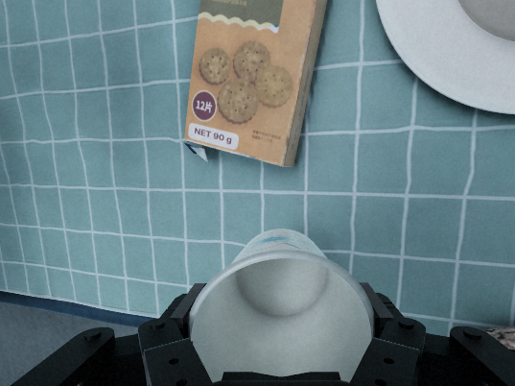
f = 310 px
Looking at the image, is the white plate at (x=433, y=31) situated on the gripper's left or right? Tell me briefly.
For the white plate at (x=433, y=31), it's right.

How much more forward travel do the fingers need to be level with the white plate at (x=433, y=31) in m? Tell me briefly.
That'd be 0.087 m.

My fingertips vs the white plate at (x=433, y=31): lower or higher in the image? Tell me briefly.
In the image, the fingertips appear lower than the white plate at (x=433, y=31).

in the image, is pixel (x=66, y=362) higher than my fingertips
No.

